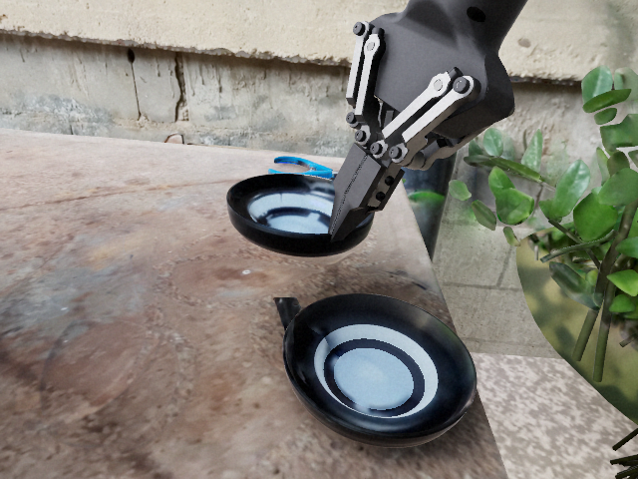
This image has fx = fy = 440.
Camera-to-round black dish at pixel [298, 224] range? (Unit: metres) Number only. 0.316
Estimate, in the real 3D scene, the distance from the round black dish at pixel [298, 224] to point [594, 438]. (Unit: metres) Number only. 1.268
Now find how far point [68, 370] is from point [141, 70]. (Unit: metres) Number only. 0.962
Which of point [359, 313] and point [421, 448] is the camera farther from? point [359, 313]
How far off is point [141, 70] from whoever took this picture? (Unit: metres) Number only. 1.036
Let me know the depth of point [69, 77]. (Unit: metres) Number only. 1.051
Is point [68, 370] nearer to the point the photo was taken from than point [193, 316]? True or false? true
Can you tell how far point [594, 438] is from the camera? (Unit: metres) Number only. 1.181
